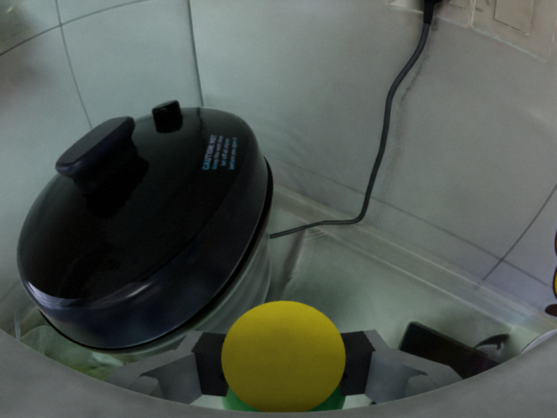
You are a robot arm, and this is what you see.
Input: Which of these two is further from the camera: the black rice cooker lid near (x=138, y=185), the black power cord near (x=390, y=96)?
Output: the black power cord
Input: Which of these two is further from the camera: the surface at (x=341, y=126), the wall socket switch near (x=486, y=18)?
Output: the surface at (x=341, y=126)
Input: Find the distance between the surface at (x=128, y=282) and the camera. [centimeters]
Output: 12.5 centimeters
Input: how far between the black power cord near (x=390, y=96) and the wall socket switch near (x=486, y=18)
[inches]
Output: 5.5 inches
